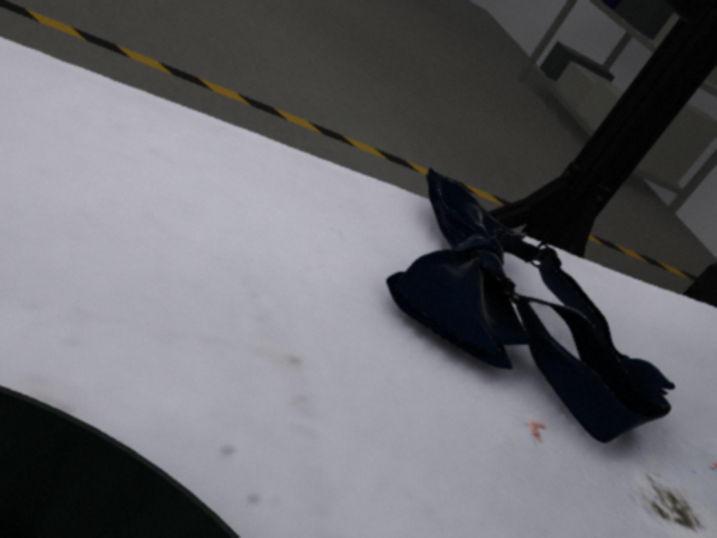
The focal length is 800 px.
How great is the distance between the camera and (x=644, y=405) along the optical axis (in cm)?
28.5

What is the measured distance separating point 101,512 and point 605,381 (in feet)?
0.665

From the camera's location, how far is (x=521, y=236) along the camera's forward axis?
35.1cm

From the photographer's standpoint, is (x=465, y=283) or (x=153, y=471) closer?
(x=153, y=471)

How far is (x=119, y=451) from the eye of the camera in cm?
13.1

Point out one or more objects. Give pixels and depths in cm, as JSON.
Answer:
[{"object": "dark navy bow tie", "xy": [479, 285], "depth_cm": 29.1}]

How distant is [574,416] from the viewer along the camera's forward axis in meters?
0.279

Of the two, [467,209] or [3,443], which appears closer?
[3,443]

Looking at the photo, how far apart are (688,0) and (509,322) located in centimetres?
29.4

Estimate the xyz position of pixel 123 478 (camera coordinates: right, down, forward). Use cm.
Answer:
(-3.9, 3.5, 13.3)

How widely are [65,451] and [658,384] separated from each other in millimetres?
236

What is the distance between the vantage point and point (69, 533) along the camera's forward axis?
0.141 m

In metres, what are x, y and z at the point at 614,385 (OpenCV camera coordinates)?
(0.092, 0.042, 0.287)

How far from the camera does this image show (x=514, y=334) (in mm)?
283

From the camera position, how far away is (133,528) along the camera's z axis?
137 mm

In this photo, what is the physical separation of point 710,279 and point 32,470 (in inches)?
27.29

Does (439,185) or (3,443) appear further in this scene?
(439,185)

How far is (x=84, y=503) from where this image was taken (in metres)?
0.138
